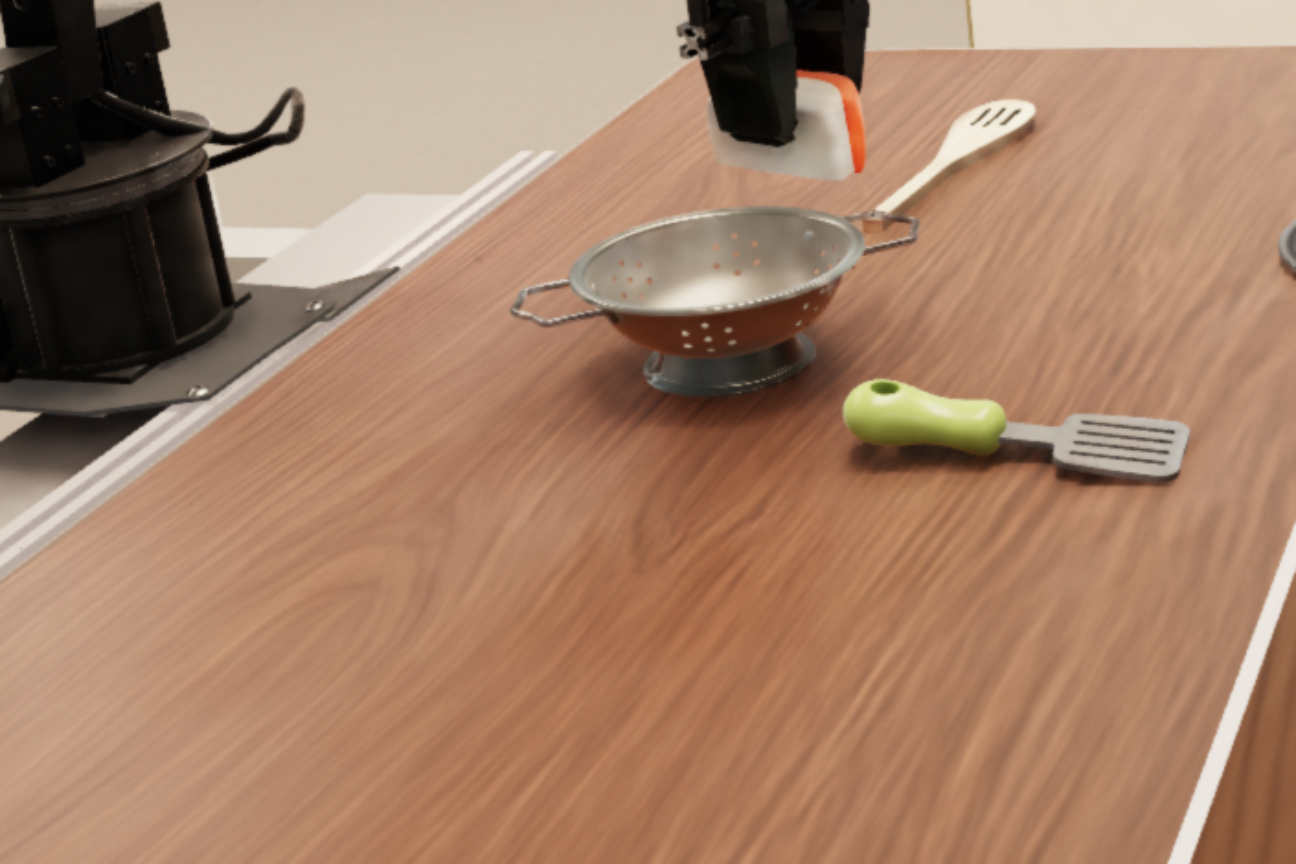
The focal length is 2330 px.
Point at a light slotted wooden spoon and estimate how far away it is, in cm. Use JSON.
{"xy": [966, 142], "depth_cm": 94.5}
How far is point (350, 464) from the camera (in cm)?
74.3
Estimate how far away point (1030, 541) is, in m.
0.632
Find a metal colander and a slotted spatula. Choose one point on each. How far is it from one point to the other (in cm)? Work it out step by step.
Metal colander: pixel (761, 328), depth ≈ 73.4 cm
Slotted spatula: pixel (982, 436), depth ≈ 67.6 cm
Difference across the image ≈ 6.7 cm
Depth difference = 73.4 - 67.6 = 5.8 cm
Total distance = √(difference across the image² + depth difference²) = √(6.7² + 5.8²) = 8.9 cm
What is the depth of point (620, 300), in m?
0.787
